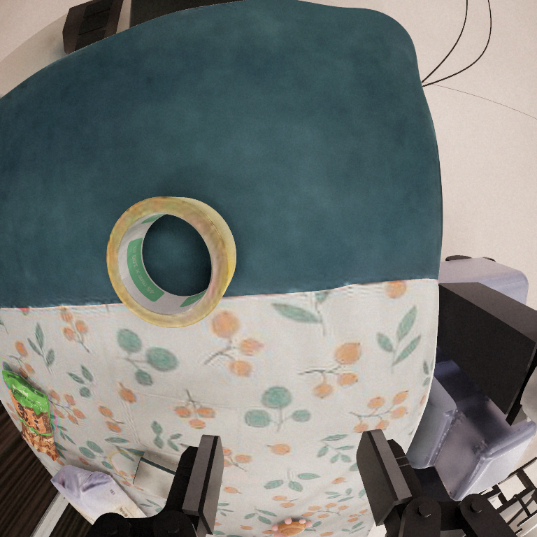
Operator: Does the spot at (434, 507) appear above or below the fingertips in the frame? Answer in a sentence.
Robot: The spot at (434, 507) appears below the fingertips in the frame.
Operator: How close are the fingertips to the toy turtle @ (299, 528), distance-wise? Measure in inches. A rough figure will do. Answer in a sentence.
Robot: Measured from the fingertips, the toy turtle @ (299, 528) is 18 inches away.
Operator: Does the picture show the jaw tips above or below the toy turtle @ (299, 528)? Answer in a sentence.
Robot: In the picture, the jaw tips are above the toy turtle @ (299, 528).
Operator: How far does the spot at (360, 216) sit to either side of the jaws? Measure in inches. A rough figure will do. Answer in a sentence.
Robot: Measured sideways from the fingers, the position of the spot at (360, 216) is 3 inches to the right.
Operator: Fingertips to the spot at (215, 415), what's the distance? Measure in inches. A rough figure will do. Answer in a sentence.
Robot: The gap from the gripper tips to the spot at (215, 415) is around 8 inches.
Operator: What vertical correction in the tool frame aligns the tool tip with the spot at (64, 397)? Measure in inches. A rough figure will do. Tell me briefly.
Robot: Shift 6 inches down.
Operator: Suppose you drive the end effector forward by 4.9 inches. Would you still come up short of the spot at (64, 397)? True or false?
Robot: True
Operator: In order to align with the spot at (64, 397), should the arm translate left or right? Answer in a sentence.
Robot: Relative to the gripper, the spot at (64, 397) is on the left.
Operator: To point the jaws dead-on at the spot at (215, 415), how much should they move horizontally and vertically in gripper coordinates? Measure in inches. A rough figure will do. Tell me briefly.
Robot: Go 3 inches to the left and 5 inches down.
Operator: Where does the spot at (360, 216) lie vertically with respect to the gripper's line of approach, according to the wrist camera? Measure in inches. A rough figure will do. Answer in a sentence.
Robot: The gripper's vertical error to the spot at (360, 216), expressed in its own frame, is 3 inches up.
